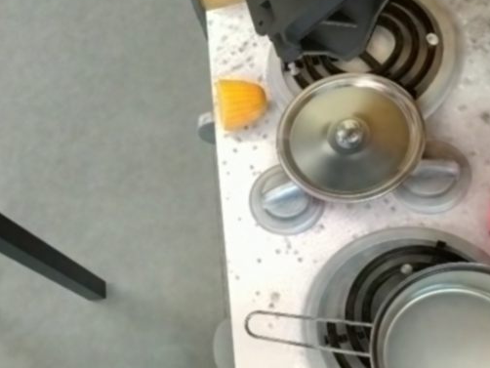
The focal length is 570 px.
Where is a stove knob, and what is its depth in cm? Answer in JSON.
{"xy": [429, 181], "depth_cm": 37.3}
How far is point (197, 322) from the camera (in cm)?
102.4
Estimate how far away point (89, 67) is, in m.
1.262
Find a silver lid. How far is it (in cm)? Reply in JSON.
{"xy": [328, 154], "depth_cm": 38.4}
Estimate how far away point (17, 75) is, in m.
1.305
